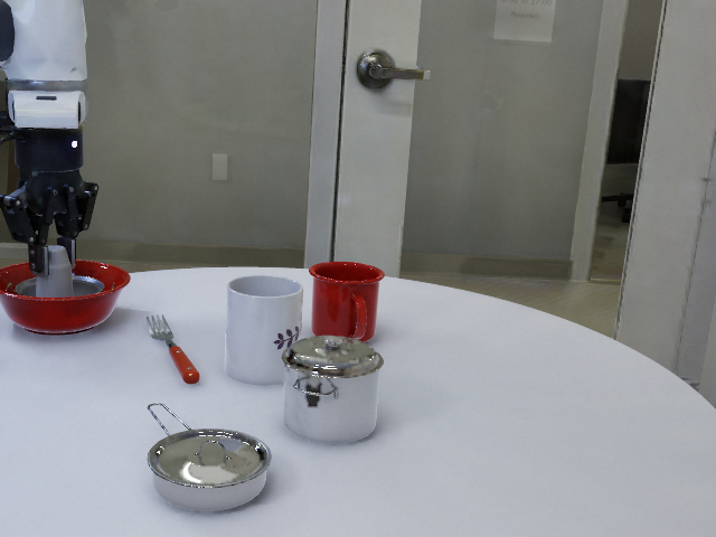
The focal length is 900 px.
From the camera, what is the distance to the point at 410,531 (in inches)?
27.06

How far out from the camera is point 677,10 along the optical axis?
7.017 feet

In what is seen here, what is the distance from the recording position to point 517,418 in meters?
0.900

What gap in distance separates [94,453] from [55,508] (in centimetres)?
9.1

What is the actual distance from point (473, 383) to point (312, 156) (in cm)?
126.5

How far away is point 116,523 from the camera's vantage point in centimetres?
67.3

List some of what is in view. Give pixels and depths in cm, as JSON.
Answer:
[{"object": "fork", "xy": [181, 366], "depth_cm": 94.4}, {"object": "small silver pan", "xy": [178, 497], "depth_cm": 69.1}, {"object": "red mug", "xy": [344, 284], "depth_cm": 104.7}, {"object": "tall silver pot", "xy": [357, 415], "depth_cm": 81.7}, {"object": "silver lid", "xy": [333, 352], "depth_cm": 81.9}, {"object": "white mug", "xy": [255, 321], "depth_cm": 92.0}]

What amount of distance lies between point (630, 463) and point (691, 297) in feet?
5.406

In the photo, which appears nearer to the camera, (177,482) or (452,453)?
(177,482)

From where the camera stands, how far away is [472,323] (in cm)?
117.9

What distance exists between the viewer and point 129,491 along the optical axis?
0.718 metres

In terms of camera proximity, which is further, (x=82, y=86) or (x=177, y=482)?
(x=82, y=86)

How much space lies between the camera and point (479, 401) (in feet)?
3.073

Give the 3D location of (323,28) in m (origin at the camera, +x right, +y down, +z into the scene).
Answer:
(-0.079, -0.558, 2.082)

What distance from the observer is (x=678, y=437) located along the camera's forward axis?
0.881 metres

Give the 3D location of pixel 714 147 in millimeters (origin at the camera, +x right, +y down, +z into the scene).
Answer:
(891, -303, 2238)

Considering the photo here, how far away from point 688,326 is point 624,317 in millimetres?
178

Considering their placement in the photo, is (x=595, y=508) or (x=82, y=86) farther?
(x=82, y=86)
